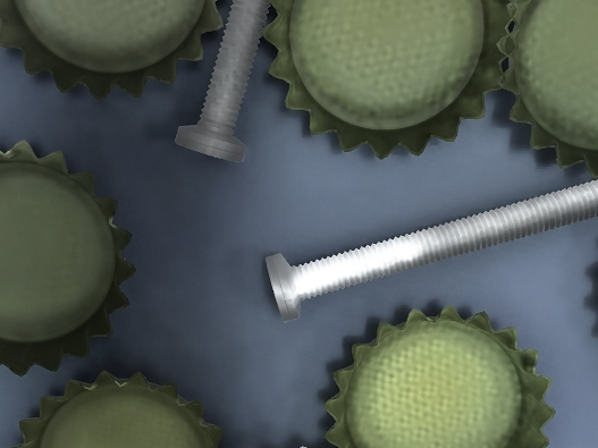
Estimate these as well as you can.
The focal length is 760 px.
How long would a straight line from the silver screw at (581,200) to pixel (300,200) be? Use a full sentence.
The real-world distance between the silver screw at (581,200) and pixel (300,200) is approximately 3.8 cm.

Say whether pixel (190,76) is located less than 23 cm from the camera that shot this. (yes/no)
yes

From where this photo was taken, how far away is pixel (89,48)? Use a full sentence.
The camera depth at pixel (89,48) is 10.0 cm.

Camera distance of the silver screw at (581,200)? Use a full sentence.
Relative to the camera, the silver screw at (581,200) sits at a depth of 10.3 cm.

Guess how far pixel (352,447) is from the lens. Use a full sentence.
Pixel (352,447) sits 11.1 cm from the camera.

